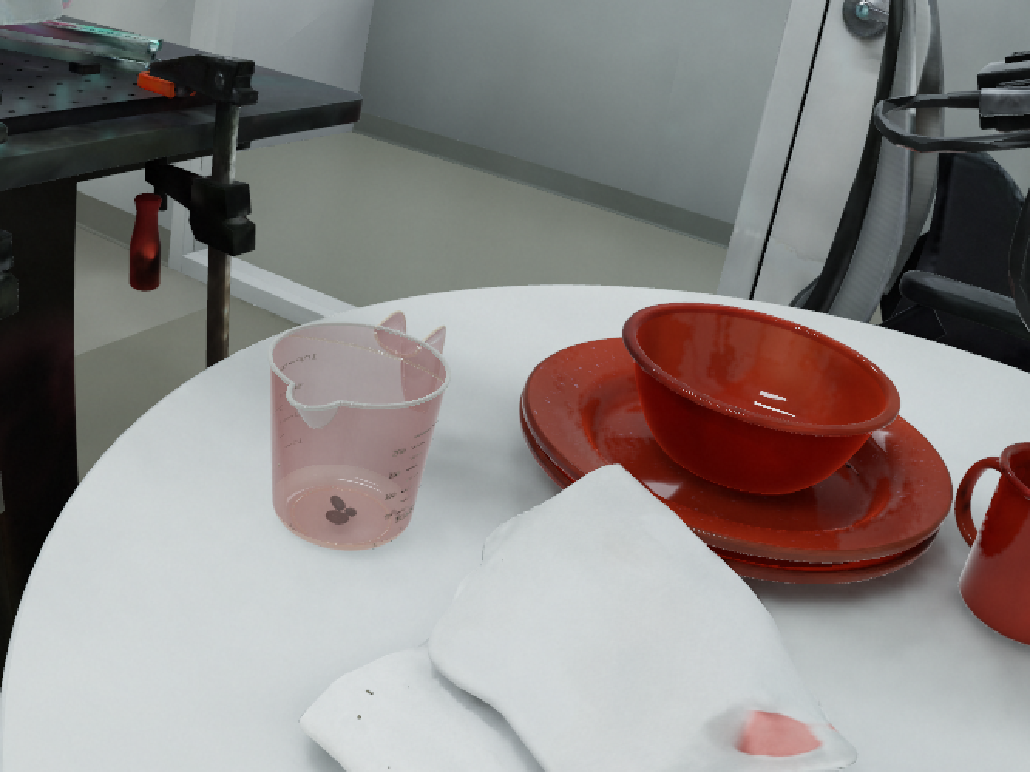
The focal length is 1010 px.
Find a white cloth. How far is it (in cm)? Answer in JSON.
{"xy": [675, 706], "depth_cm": 31.8}
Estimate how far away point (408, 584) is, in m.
0.434
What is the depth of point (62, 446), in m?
0.696
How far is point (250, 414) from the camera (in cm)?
54.2
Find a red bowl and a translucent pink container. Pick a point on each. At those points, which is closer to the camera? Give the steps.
Red bowl: at (765, 372), depth ≈ 63.6 cm
Translucent pink container: at (342, 476), depth ≈ 42.0 cm
Depths: 42.0 < 63.6
Closer to the camera: translucent pink container
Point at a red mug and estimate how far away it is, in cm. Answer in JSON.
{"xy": [1013, 561], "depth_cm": 46.3}
